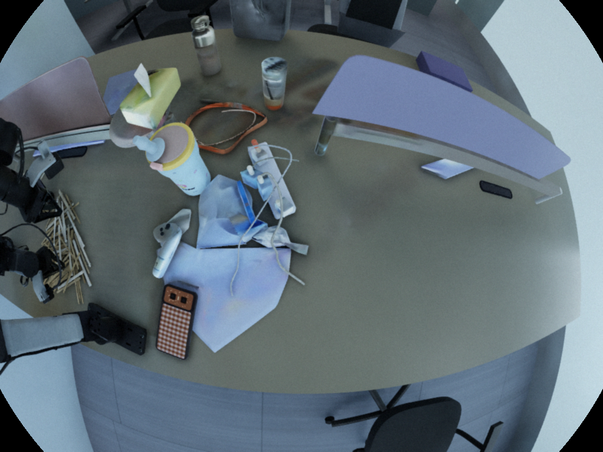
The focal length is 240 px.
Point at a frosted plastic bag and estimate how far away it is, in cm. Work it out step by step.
Pixel: (214, 201)
Edges: (223, 245), (226, 177)
Apparent size = √((226 − 223)² + (245 − 177)²) = 68 px
Actual size ≈ 15.3 cm
Depth = focal length × actual size / apparent size = 240 × 15.3 / 68 = 54.0 cm
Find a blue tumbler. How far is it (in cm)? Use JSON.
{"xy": [194, 182], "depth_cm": 46.5}
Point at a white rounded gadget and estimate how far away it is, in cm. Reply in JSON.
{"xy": [168, 230], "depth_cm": 46.8}
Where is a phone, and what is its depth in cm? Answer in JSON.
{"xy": [175, 345], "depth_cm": 43.4}
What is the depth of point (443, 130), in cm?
43.2
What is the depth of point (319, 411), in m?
1.066
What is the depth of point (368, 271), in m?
0.531
